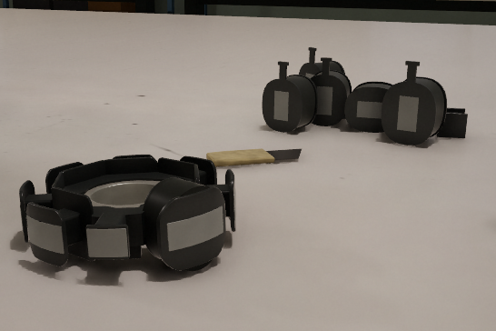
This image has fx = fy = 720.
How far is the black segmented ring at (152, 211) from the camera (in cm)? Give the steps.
Actual span ≈ 8.2 cm
Edge pixels: (20, 208), (236, 214)
Span in pixels = √((236 − 20)² + (214 − 208)²) = 216 px
Distance = focal length × actual span ÷ span in pixels = 720 × 8.2 ÷ 216 = 27.3 cm
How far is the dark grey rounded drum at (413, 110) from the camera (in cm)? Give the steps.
Actual span ≈ 4.2 cm
Edge pixels: (394, 141), (433, 79)
Span in pixels = √((433 − 394)² + (141 − 79)²) = 73 px
Distance = focal length × actual span ÷ span in pixels = 720 × 4.2 ÷ 73 = 41.4 cm
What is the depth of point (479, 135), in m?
0.440
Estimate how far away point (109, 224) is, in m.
0.246
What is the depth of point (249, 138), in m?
0.441
